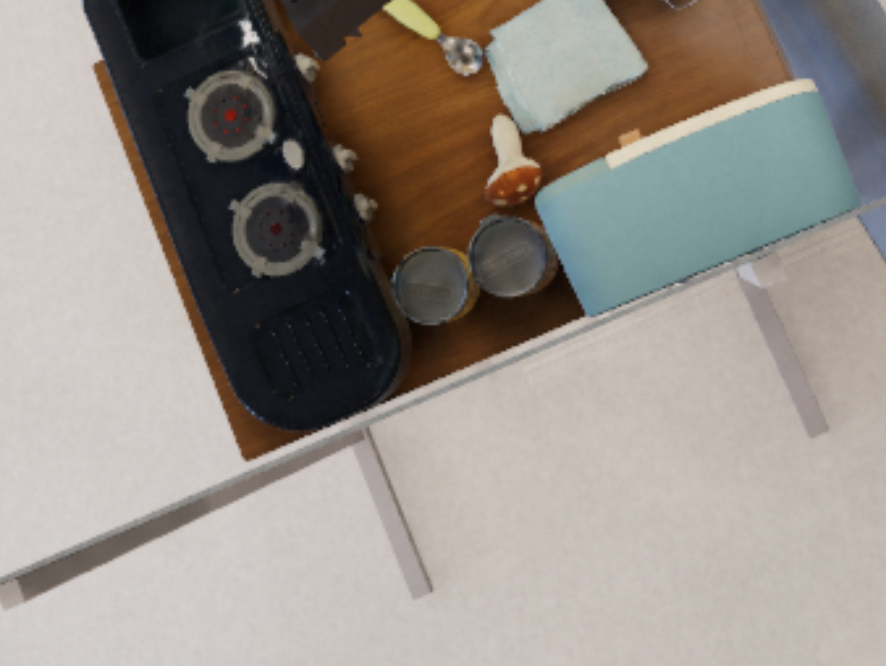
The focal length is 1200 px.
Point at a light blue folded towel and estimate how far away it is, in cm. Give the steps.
Pixel: (596, 58)
Endpoints: (498, 90), (618, 22)
Apparent size = √((618 - 498)² + (90 - 22)²) = 138 px
True size ≈ 12.2 cm
Depth = focal length · true size / apparent size = 1200 · 12.2 / 138 = 106.1 cm
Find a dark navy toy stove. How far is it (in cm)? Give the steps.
Pixel: (297, 232)
Endpoints: (162, 216), (340, 145)
Apparent size = √((340 - 162)² + (216 - 145)²) = 192 px
True size ≈ 17.2 cm
Depth = focal length · true size / apparent size = 1200 · 17.2 / 192 = 107.5 cm
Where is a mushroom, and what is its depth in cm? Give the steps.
Pixel: (515, 174)
Endpoints: (513, 204), (518, 132)
Apparent size = √((518 - 513)² + (204 - 132)²) = 72 px
True size ≈ 6.5 cm
Depth = focal length · true size / apparent size = 1200 · 6.5 / 72 = 108.3 cm
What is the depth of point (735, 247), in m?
0.88
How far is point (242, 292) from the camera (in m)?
1.06
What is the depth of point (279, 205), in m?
1.06
